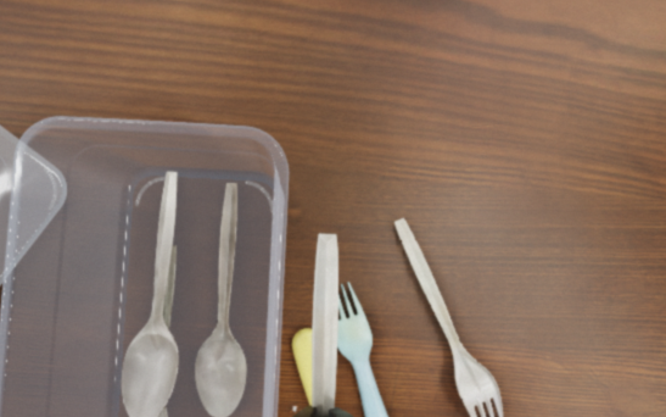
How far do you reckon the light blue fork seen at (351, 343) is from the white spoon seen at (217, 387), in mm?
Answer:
96
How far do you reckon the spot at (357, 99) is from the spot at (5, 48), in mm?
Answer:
260
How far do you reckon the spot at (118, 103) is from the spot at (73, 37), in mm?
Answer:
59
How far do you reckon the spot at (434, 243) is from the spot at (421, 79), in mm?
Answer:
122
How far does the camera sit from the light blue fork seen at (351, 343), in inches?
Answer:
11.0
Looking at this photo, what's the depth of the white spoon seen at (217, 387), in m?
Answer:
0.272
